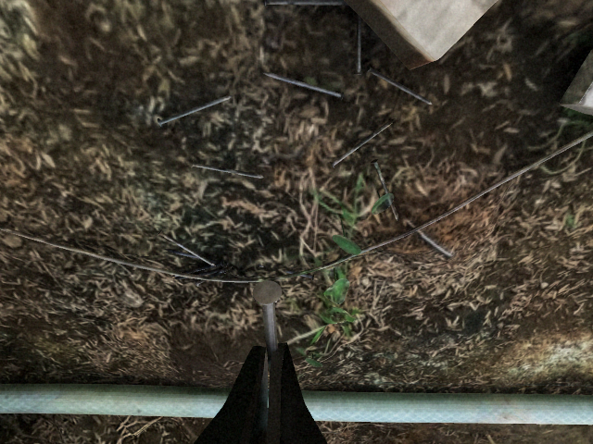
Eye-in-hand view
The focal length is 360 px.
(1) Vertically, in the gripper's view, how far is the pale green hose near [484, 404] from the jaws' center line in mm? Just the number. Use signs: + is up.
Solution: -152
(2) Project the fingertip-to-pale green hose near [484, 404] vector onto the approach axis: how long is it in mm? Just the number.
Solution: 153
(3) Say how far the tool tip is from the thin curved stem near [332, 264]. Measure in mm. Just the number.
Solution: 114
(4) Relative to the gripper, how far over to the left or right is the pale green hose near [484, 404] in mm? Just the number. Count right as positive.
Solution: 171
